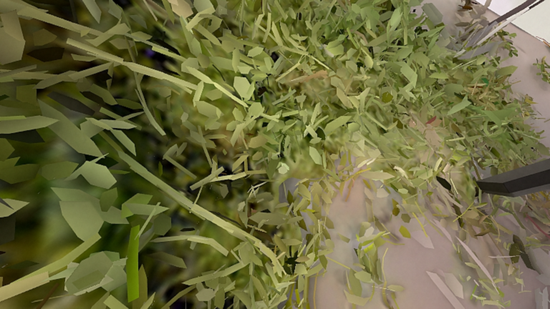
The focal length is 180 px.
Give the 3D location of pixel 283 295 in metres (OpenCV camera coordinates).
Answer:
(0.004, 0.069, 0.088)

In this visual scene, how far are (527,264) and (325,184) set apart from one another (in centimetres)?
16.8

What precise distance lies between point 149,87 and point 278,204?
90 mm

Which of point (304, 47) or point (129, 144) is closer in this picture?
point (129, 144)

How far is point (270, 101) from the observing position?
11.8 centimetres

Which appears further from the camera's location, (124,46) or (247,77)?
(247,77)

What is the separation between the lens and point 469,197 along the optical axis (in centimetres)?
14.3

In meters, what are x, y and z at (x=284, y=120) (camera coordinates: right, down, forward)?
(0.006, -0.023, 0.120)

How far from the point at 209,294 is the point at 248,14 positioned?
0.155 m

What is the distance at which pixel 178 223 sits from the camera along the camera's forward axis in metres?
0.072

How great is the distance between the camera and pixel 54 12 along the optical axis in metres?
0.062

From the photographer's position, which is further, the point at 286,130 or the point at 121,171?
the point at 286,130

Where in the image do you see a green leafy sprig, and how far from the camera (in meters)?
(545, 75), 0.228 meters

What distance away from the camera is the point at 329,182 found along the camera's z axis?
0.404 ft

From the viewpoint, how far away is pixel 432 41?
16.5 cm

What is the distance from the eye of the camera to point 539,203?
0.157 metres

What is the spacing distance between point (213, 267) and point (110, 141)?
62 mm

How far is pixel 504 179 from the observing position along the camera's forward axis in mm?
116
